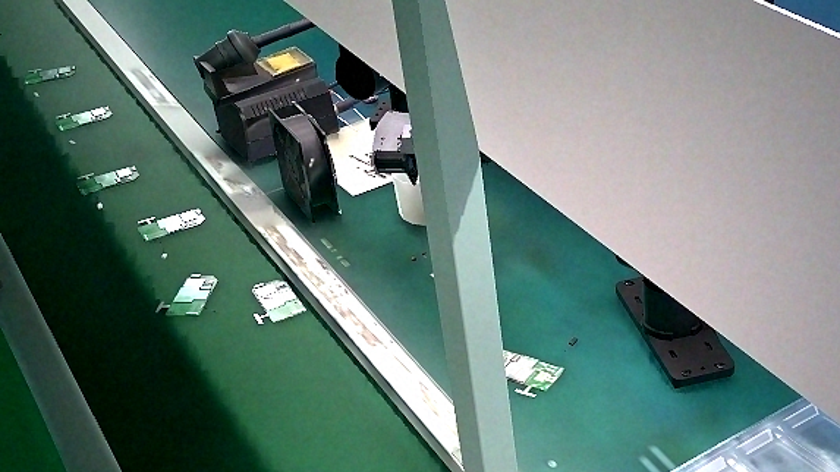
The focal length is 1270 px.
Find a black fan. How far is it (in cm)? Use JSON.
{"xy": [314, 188], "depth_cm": 166.5}
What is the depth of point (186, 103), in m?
2.05
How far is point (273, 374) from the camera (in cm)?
146.4
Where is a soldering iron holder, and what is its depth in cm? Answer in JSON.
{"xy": [220, 68], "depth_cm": 181.7}
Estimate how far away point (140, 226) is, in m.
1.78
